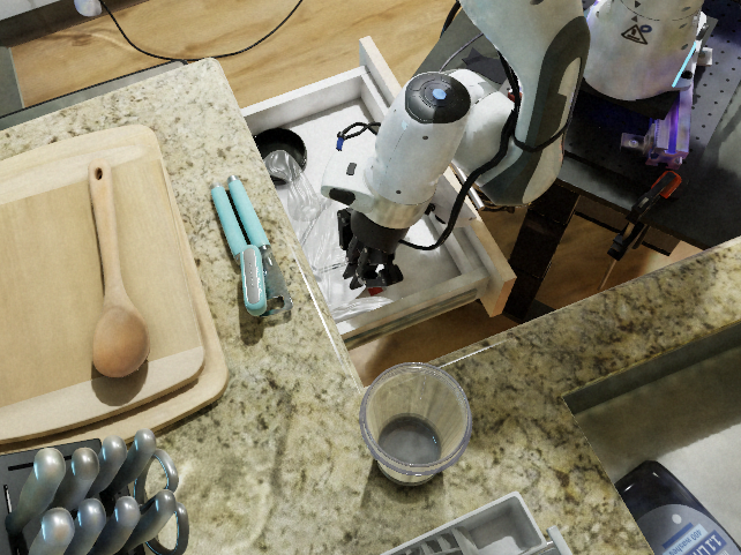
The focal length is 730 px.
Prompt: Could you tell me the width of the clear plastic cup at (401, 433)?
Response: 103 mm

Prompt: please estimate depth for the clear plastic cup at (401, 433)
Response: 818 mm

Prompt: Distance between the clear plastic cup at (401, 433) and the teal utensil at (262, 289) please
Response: 228 mm

